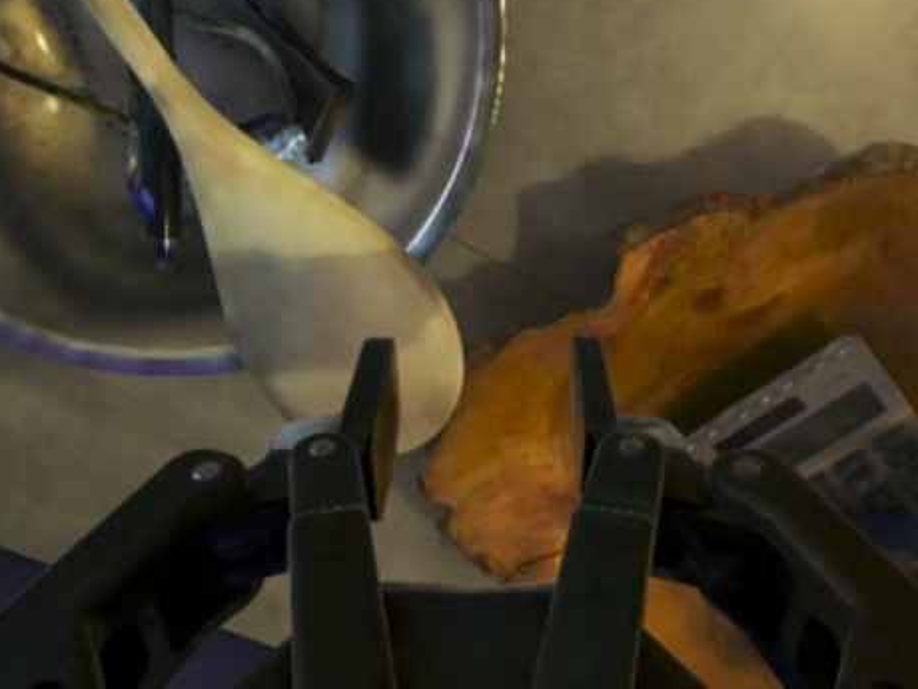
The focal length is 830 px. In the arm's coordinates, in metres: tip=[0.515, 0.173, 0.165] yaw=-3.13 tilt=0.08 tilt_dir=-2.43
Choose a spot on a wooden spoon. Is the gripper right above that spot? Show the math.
Wooden spoon: pixel (314, 248)
Where the gripper would land: (470, 205)
Gap right in the image ≈ -0.046 m
Gap up in the image ≈ 0.011 m (measured in the arm's xy plane; from this camera angle, the point appears below the landing spot)
Image right, in the arm's axes = (cos(yaw), sin(yaw)) = (cos(-3.13), sin(-3.13)) = (-1.000, -0.012)
Image up, in the arm's axes = (-sin(yaw), cos(yaw)) = (0.012, -1.000)
Move = gap right * image right + gap up * image up = -0.046 * (-1.000, -0.012) + 0.011 * (0.012, -1.000) = (0.046, -0.010) m
Target = tip + move = (0.515, 0.173) + (0.046, -0.010) = (0.561, 0.163) m
Distance to move = sqrt(0.046^2 + (-0.010)^2) = 0.047 m
Lined up (within 0.02 m)? 0.047 >= 0.02, so no
